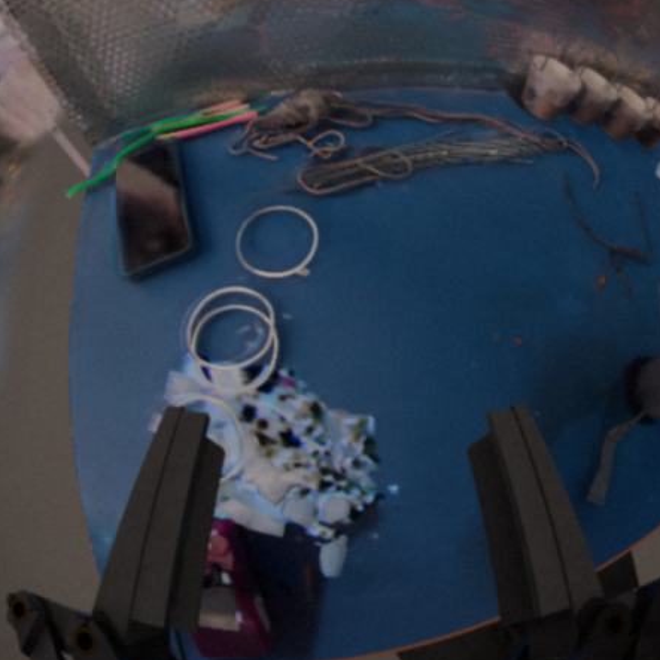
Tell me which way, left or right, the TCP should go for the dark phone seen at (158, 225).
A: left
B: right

A

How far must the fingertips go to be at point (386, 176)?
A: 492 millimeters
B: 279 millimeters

B

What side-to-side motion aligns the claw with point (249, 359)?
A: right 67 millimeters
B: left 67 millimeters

B

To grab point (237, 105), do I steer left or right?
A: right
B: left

B

